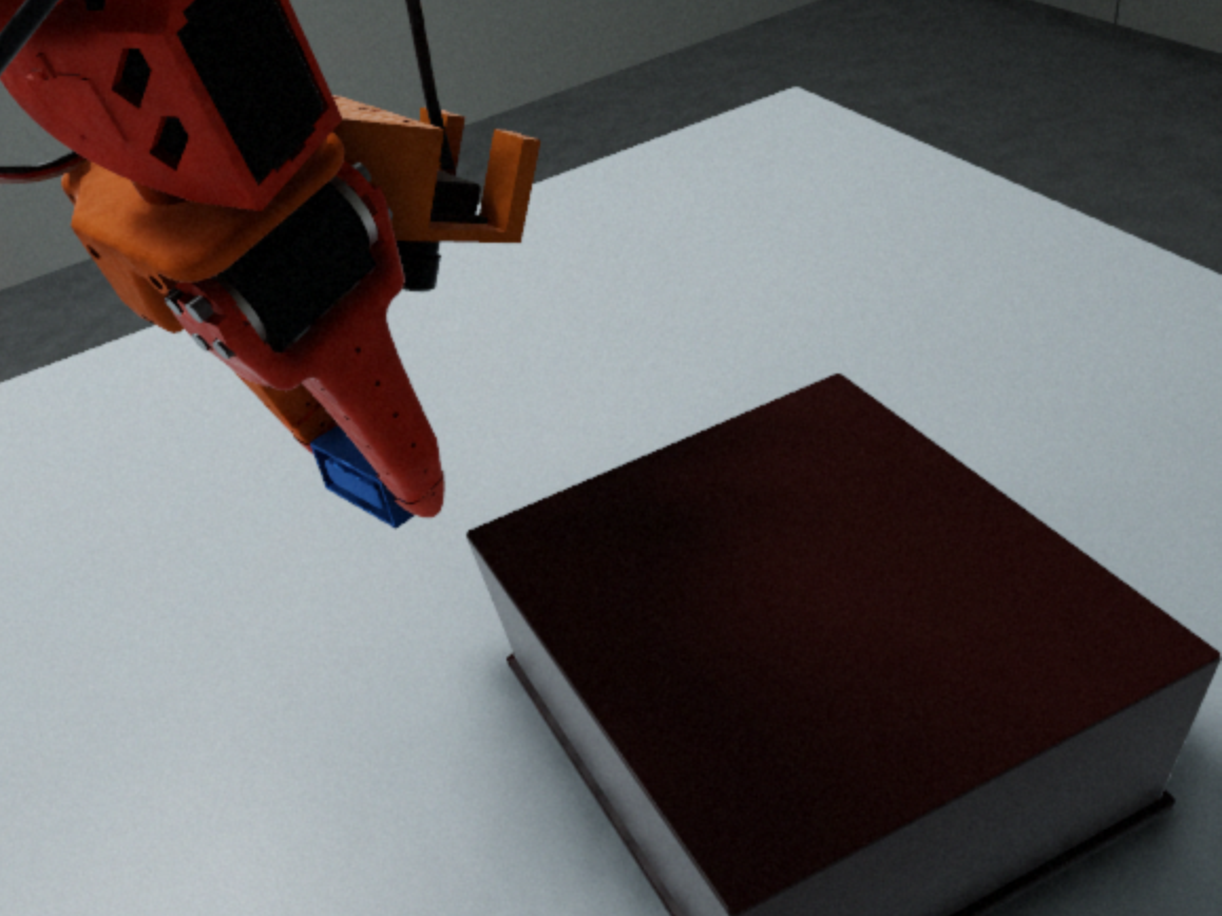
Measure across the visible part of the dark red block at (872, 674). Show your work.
True span: about 13.8 cm
Edges: (729, 420), (1002, 905)
Span in the image = sqrt((1002 - 729)^2 + (905 - 420)^2) = 557 px
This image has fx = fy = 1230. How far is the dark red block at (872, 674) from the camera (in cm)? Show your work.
Depth = focal length * true span / span in the image = 1230 * 13.8 / 557 = 30.5 cm
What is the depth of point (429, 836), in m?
0.314
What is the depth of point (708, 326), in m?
0.475
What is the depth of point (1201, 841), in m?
0.277
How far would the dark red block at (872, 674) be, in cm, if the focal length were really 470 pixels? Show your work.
Depth = focal length * true span / span in the image = 470 * 13.8 / 557 = 11.6 cm
